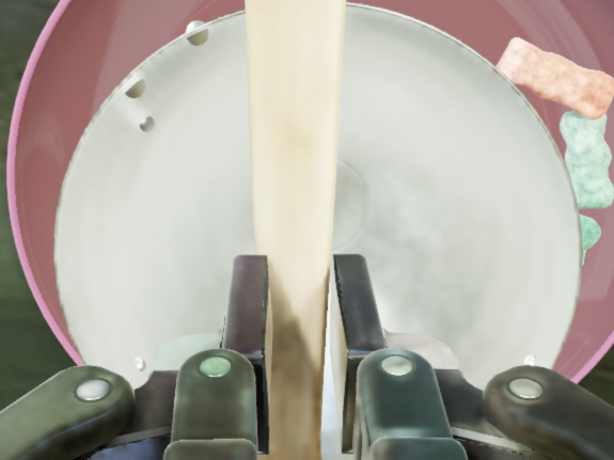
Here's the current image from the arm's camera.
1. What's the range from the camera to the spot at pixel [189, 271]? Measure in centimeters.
About 24.6 centimeters.
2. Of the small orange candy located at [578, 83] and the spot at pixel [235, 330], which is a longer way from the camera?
The small orange candy located at [578, 83].
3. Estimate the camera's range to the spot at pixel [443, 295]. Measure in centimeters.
About 24.3 centimeters.
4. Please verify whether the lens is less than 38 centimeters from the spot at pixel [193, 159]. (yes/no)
Yes.
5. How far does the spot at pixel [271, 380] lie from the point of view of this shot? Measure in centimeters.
About 17.8 centimeters.
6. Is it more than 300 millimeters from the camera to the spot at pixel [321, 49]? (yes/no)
No.
